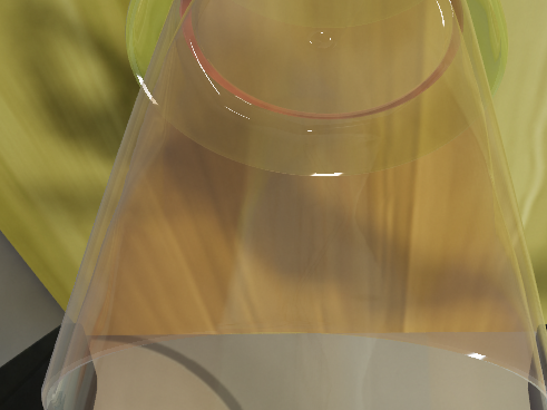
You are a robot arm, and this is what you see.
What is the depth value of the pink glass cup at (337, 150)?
Approx. 9.5 centimetres
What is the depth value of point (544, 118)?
Approx. 35.3 centimetres
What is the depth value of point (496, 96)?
Approx. 34.3 centimetres
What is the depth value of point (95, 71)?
Approx. 34.7 centimetres
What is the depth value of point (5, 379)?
Approx. 10.6 centimetres
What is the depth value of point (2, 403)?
Approx. 10.0 centimetres
